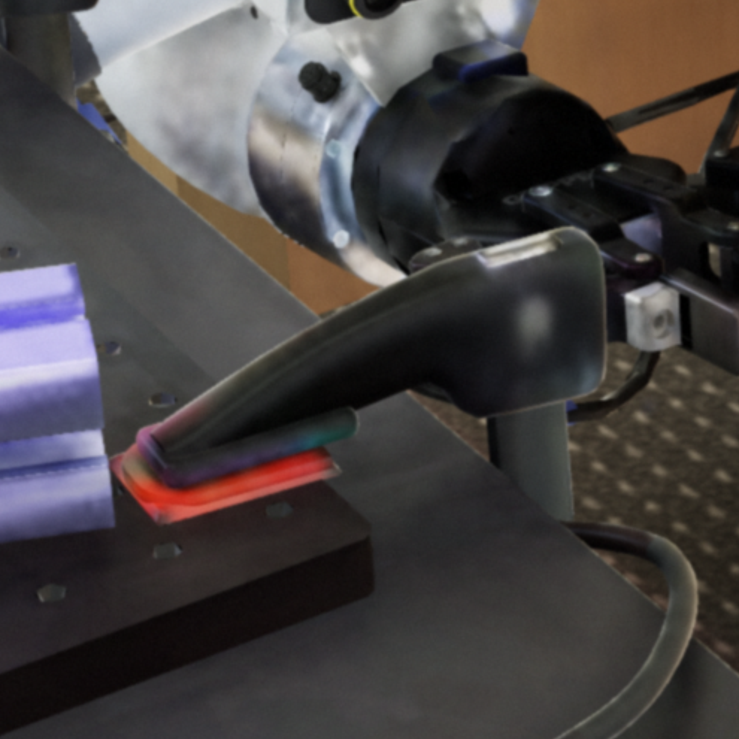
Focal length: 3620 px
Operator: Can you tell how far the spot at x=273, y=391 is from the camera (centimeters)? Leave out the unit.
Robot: 73.3
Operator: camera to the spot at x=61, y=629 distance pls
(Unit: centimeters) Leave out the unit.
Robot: 69.7
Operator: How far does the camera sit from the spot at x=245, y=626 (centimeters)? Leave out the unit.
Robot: 71.2
